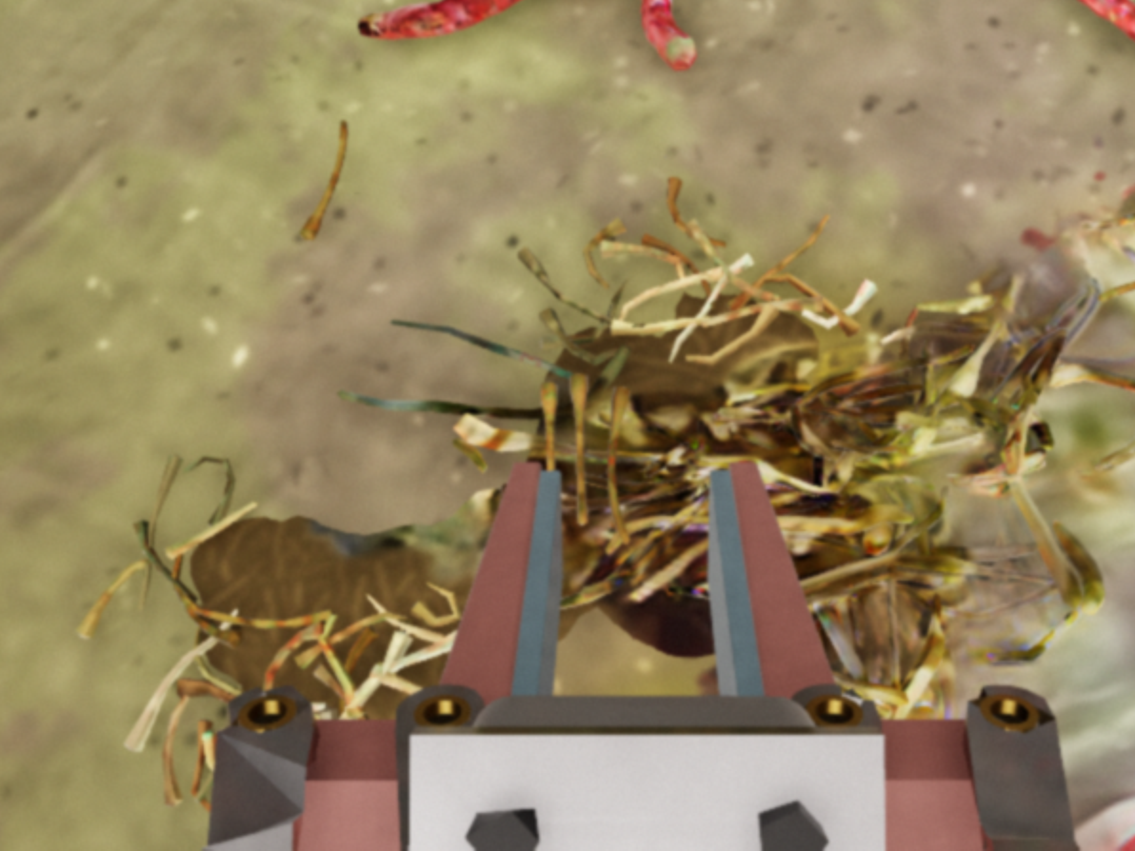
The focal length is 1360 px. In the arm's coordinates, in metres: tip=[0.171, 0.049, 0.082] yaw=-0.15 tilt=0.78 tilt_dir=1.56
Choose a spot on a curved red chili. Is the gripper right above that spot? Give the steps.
Curved red chili: at (416, 23)
Where the gripper would land: (694, 642)
Gap right in the image ~ -0.072 m
Gap up in the image ~ 0.165 m
Image right, in the arm's axes = (cos(yaw), sin(yaw)) = (cos(-0.15), sin(-0.15)) = (0.989, -0.149)
Image up, in the arm's axes = (-sin(yaw), cos(yaw)) = (0.149, 0.989)
Move = gap right * image right + gap up * image up = -0.072 * (0.989, -0.149) + 0.165 * (0.149, 0.989) = (-0.047, 0.174) m
Target = tip + move = (0.171, 0.049) + (-0.047, 0.174) = (0.124, 0.223) m
Length of the move = sqrt((-0.047)**2 + 0.174**2) = 0.180 m
Lined up (within 0.02 m)? 0.180 >= 0.02, so no
